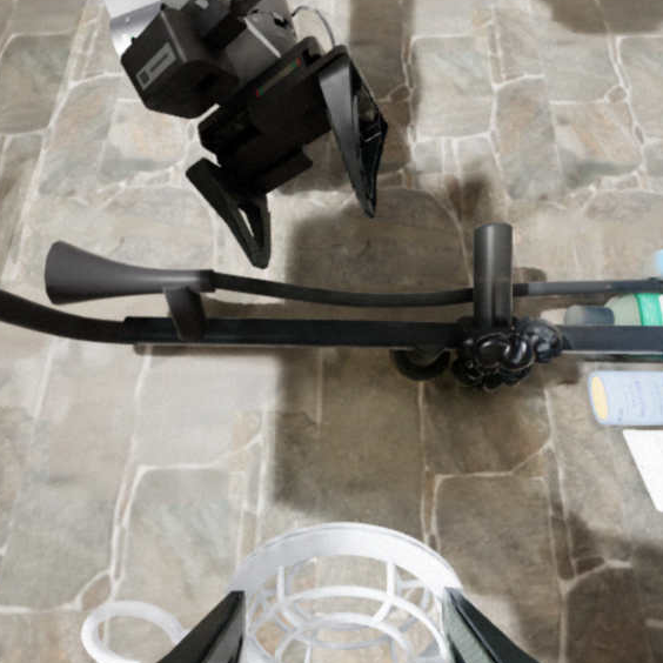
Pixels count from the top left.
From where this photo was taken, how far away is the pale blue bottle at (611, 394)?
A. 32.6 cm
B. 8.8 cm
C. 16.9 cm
A
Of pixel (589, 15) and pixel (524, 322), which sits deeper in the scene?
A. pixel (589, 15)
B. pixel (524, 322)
A
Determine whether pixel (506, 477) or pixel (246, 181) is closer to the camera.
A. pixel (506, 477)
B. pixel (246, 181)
B
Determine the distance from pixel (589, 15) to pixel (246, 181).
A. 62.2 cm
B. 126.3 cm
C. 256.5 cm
A
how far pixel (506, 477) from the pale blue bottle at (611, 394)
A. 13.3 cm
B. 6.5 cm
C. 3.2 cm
A
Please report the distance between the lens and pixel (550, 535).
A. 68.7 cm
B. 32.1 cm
B
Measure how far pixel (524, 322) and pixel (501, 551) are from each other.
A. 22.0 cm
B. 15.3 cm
A
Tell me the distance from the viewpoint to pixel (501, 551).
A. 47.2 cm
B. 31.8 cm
B
